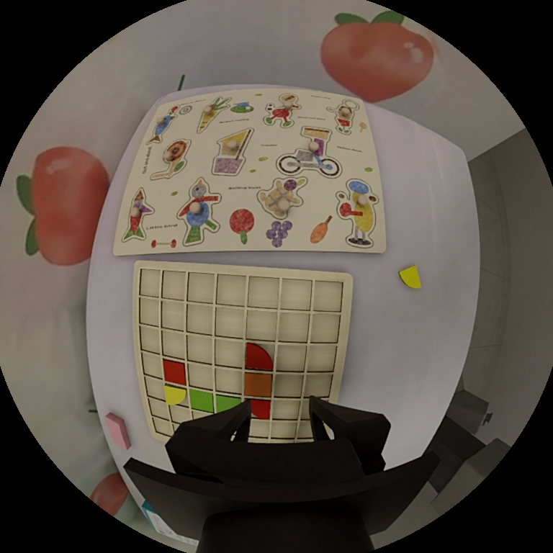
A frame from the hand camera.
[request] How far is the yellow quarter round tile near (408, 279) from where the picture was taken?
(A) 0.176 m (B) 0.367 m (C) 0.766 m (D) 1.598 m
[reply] A
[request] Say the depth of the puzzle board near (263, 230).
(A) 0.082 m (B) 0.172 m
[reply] B
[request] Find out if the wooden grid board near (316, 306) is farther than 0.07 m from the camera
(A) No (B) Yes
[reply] B
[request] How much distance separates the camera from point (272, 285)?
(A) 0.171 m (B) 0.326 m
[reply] A
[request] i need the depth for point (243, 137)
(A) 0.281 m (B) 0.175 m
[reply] B
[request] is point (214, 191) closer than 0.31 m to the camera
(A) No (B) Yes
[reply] B
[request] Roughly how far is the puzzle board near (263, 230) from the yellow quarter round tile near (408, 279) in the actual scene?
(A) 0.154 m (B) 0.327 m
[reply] A
